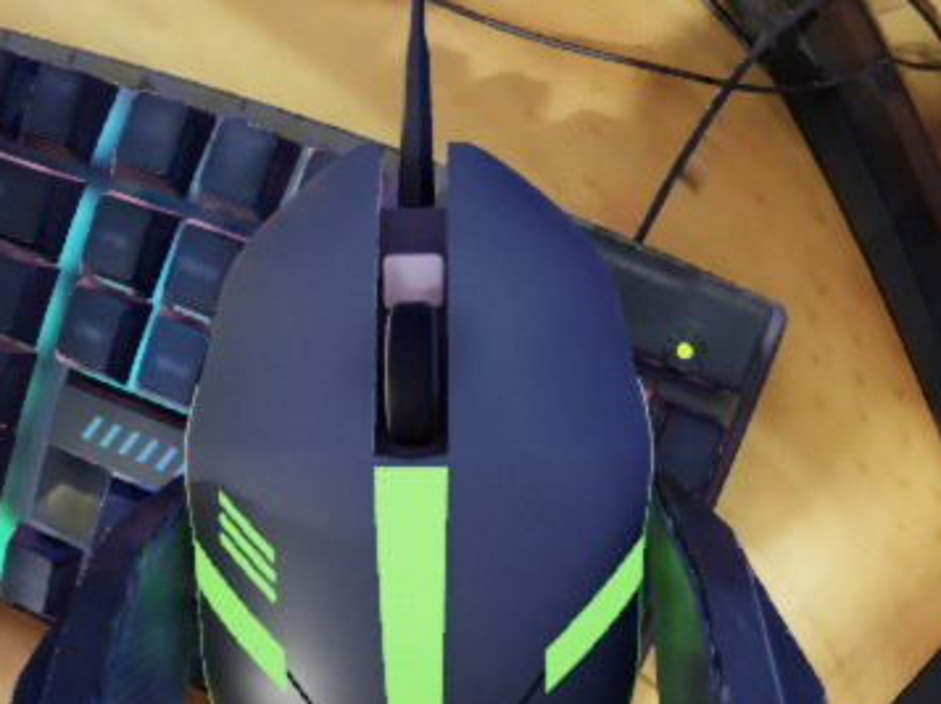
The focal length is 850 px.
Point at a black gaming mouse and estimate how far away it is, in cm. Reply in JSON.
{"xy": [452, 663], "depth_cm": 10.1}
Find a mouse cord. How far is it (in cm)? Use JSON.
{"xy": [423, 177], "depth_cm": 11.9}
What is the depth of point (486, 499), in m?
0.102
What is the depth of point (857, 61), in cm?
17.7
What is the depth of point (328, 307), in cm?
10.9
